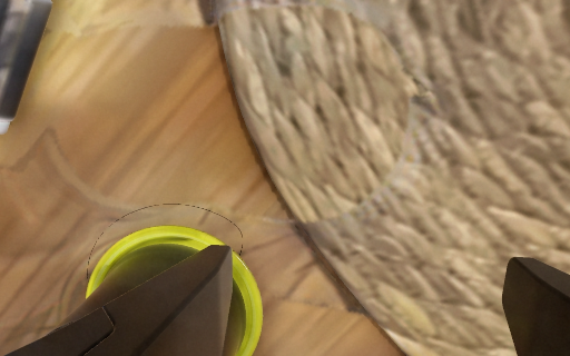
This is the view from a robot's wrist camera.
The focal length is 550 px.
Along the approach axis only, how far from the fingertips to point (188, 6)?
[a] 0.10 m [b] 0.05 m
[a]

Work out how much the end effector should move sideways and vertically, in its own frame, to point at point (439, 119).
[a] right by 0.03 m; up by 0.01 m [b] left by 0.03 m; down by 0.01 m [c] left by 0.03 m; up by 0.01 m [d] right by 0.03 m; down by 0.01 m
[a]

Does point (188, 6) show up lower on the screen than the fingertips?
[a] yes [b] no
[b]

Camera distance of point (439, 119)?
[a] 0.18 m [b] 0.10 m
[a]

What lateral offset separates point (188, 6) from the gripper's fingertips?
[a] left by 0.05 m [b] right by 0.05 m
[a]

